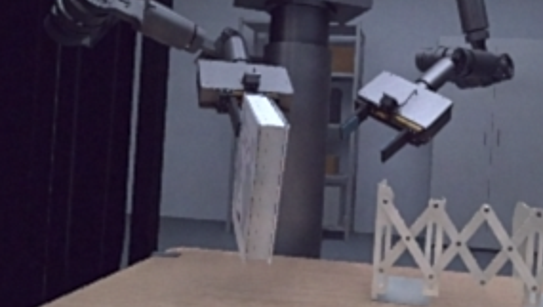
Input: Distance, the white hardcover book at (265,143) to the expandable metal book stand at (418,288)?
Output: Roughly 350 mm.
Input: Please report the distance between the lens and the white hardcover book at (265,143).
Output: Roughly 613 mm.
Input: Please report the distance between the lens and the surface at (366,304).
Output: Roughly 662 mm.
